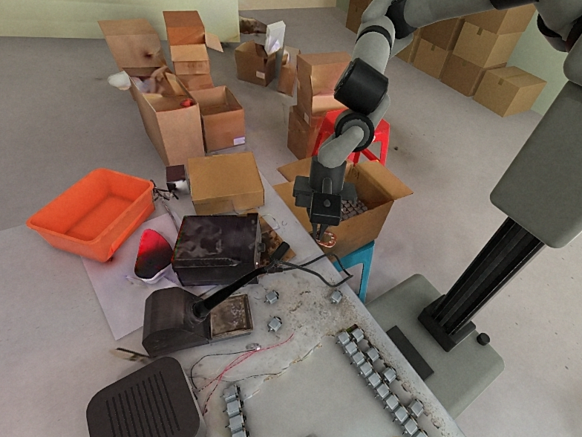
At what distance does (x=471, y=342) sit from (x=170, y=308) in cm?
114.0

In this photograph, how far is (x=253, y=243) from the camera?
58.3cm

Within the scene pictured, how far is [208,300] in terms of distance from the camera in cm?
51.2

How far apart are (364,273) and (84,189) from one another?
924 mm

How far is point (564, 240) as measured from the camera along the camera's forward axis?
0.548 m

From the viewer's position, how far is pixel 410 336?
3.840 feet

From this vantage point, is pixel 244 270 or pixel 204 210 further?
pixel 204 210

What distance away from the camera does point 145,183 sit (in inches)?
27.95

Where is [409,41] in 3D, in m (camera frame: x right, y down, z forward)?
(0.242, -0.359, 0.606)

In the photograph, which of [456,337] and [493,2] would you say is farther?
[456,337]

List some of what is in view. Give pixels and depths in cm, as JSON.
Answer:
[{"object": "orange tub", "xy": [77, 221], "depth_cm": 71.1}, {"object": "black soldering station", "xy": [238, 255], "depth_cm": 56.8}, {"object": "small closed carton", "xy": [228, 186], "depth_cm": 73.3}, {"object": "black soldering iron stand", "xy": [168, 305], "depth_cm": 50.5}]

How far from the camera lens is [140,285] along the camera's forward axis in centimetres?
62.1

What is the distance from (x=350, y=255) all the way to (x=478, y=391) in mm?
648

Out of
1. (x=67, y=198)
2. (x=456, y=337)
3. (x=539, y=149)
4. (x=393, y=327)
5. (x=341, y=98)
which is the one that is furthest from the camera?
(x=393, y=327)

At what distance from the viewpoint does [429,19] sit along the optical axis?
54.1cm

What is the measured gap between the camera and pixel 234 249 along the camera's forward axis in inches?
22.70

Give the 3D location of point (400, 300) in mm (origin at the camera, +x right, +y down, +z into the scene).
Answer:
(453, 335, 1268)

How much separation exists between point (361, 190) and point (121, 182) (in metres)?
0.753
